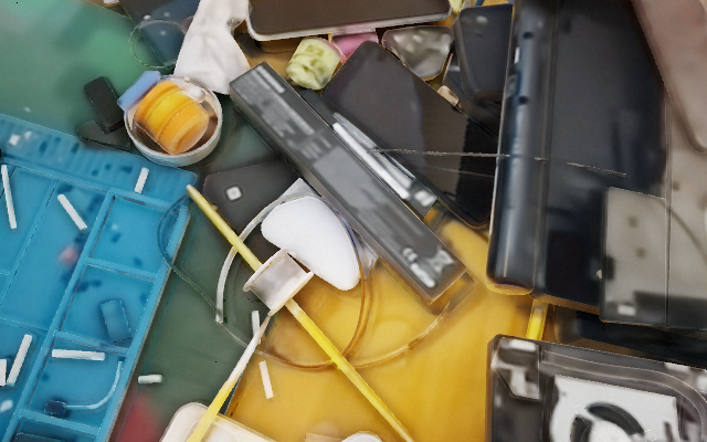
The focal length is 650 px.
### is the pale yellow-green block at column 312, row 54 further away than 20 centimetres from cam
yep

### is the yellow pencil at column 302, row 315 further away than 80 centimetres from cam
nope

### is the thin white stick at column 11, row 223 further away than 20 centimetres from cam
yep

### is the dark grey laptop battery at column 392, row 201 further away than 60 centimetres from cam
nope

### is the orange tape roll at column 169, row 113 further away than 20 centimetres from cam
yep

### is the surface at column 703, row 327 further away than 90 centimetres from cam
nope

### Need depth of the surface at column 0, row 338 from the camera. Report lengths in cm. Roughly is fine.
39 centimetres

### What's the camera's distance to the surface at column 488, row 272? Report lengths in cm. Roughly is fine.
41 centimetres

